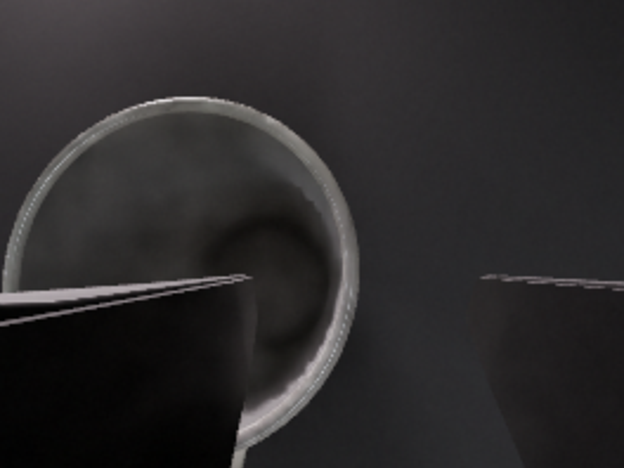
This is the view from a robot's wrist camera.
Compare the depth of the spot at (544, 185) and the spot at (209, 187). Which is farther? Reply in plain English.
That's the spot at (544, 185).
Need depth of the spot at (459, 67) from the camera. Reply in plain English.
Around 23.4 centimeters.
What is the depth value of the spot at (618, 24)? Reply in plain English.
I'd say 23.0 centimeters.
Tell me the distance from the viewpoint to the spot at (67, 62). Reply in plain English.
It's roughly 25.2 centimeters from the lens.
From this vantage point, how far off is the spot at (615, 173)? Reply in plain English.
The depth is 22.0 centimeters.
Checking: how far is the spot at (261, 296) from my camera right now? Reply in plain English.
Estimated at 22.0 centimeters.
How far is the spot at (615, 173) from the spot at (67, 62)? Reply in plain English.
Close to 30.4 centimeters.
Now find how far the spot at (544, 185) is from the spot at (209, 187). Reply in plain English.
The distance is about 16.7 centimeters.
